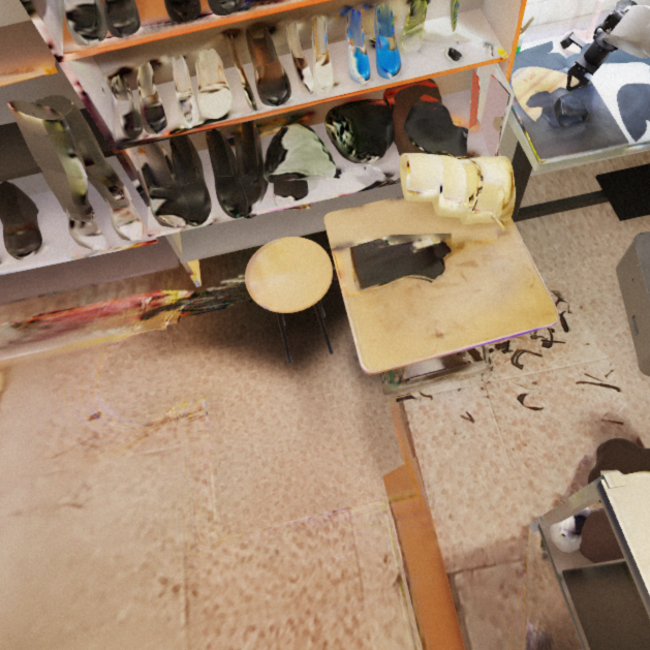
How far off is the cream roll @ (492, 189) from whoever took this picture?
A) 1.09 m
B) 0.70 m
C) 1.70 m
C

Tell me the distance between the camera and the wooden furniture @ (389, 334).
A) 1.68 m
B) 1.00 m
A

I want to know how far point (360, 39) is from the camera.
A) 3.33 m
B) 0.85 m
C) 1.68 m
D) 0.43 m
C

